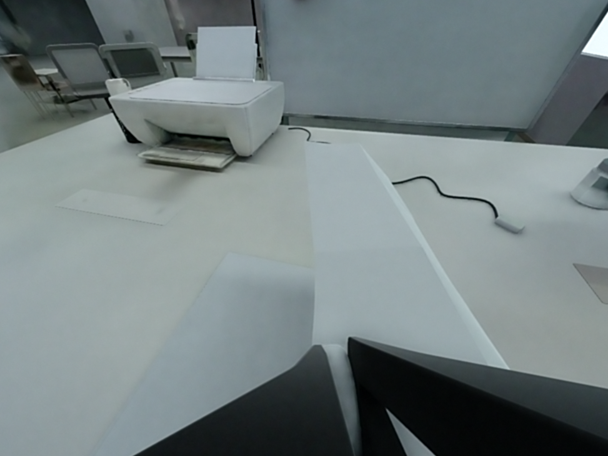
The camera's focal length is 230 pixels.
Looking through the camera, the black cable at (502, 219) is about 17.5 inches away.
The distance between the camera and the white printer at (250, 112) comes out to 22.7 inches.
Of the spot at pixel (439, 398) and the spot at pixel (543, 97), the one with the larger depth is the spot at pixel (543, 97).
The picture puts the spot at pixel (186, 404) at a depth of 9.6 inches.
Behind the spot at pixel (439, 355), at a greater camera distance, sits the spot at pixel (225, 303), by 10.0 inches.
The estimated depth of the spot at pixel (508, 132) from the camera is 31.8 inches.
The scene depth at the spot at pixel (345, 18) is 27.5 inches.
